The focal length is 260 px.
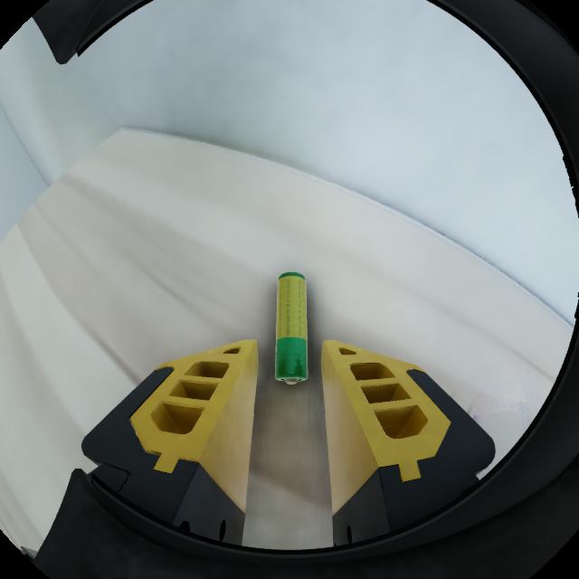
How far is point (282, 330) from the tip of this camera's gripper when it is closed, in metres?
0.01

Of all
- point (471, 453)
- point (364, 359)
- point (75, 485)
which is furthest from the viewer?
point (364, 359)

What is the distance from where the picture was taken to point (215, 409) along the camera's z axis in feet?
0.17

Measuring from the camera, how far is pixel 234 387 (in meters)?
0.06

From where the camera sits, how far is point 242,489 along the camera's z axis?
6.5 centimetres

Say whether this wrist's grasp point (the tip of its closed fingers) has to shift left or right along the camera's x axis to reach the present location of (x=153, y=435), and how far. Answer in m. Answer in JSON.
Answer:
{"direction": "left", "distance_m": 0.026}

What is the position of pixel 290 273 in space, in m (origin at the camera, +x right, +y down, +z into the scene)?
(0.001, -0.007, 0.119)

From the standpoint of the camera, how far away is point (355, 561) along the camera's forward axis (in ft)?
0.03

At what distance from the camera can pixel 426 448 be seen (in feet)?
0.12

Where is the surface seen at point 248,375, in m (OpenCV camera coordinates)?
(-0.013, 0.028, 0.080)

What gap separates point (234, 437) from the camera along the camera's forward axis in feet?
0.20

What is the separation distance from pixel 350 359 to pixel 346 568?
0.225 ft

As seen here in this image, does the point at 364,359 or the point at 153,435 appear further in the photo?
the point at 364,359

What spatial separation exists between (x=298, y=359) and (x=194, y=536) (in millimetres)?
93

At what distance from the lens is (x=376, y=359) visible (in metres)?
0.07

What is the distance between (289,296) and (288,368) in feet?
0.10

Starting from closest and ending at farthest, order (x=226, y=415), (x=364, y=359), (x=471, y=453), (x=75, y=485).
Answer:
(x=75, y=485), (x=471, y=453), (x=226, y=415), (x=364, y=359)

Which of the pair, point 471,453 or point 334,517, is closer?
point 471,453

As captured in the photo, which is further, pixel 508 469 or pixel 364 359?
pixel 364 359

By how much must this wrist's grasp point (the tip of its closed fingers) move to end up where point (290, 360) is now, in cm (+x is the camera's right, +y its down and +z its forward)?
(0.1, 0.5, 0.3)

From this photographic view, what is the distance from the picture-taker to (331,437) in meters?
0.07

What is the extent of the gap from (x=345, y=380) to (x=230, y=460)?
0.119ft

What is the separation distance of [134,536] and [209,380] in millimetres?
55

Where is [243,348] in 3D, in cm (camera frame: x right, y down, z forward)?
(-1.5, 2.0, 8.5)

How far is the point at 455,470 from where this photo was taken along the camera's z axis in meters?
0.03

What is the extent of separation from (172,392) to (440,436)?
61 millimetres

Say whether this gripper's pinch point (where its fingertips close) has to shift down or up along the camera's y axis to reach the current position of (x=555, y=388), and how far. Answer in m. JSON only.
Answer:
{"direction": "up", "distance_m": 0.018}
